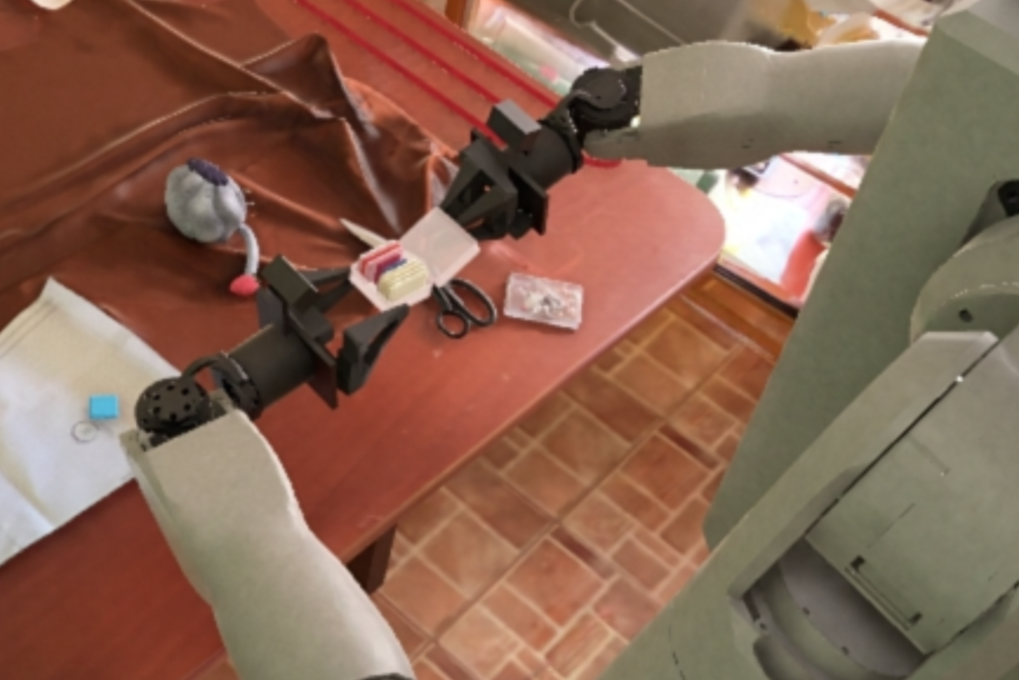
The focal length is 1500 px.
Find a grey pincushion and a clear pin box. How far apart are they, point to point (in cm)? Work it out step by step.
Grey pincushion: at (196, 194), depth ≈ 153.2 cm
Clear pin box: at (530, 304), depth ≈ 154.9 cm
Difference across the image ≈ 36.2 cm
Depth difference = 154.9 - 153.2 = 1.7 cm
Distance = √(difference across the image² + depth difference²) = √(36.2² + 1.7²) = 36.2 cm
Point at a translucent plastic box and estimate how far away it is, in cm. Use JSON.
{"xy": [424, 243], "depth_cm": 132.8}
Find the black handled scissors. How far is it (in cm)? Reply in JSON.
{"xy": [443, 300], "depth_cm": 154.7}
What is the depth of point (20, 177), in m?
1.62
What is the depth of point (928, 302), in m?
0.72
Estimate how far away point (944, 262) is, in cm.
75.1
